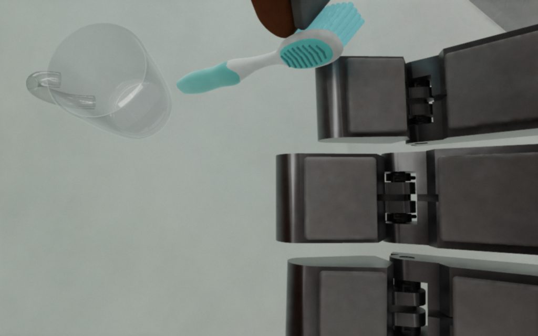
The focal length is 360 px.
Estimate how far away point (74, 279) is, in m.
0.329
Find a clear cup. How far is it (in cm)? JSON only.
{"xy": [96, 94], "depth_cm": 33.6}
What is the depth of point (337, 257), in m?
0.124
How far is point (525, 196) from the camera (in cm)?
10.0
